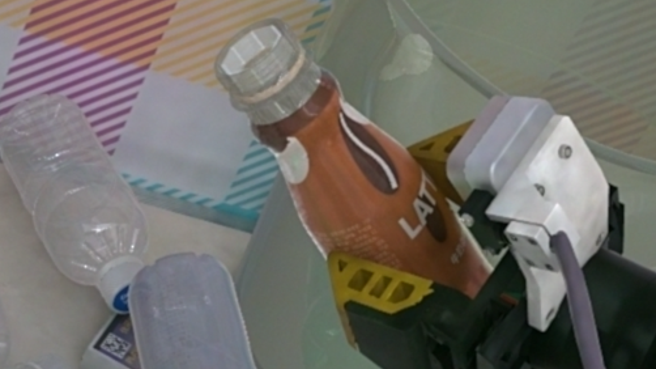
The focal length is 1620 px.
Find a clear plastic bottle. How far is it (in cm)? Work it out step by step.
Pixel: (92, 221)
Edges: (30, 212), (113, 166)
Size in the image = √((113 − 30)² + (212 − 166)²) = 95 px
Actual size ≈ 6.0 cm
Depth = focal length × actual size / size in the image = 1620 × 6.0 / 95 = 102.3 cm
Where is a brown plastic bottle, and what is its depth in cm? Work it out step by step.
Pixel: (293, 113)
Edges: (298, 214), (389, 136)
Size in the image = √((389 − 298)² + (214 − 136)²) = 120 px
Actual size ≈ 5.1 cm
Depth = focal length × actual size / size in the image = 1620 × 5.1 / 120 = 68.8 cm
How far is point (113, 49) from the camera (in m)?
1.08
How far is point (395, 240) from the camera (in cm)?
67.9
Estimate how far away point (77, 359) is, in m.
0.97
